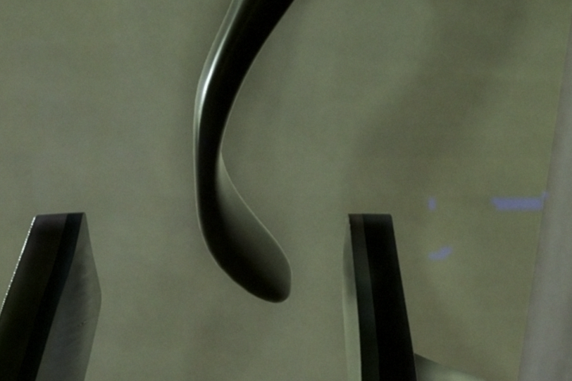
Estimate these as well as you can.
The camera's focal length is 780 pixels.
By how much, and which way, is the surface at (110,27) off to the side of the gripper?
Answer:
Left by 3.2 cm
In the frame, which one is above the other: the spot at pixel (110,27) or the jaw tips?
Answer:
The spot at pixel (110,27)
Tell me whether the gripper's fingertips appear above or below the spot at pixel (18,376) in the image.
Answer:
Above
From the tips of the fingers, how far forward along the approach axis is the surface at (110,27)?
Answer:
~7.8 cm
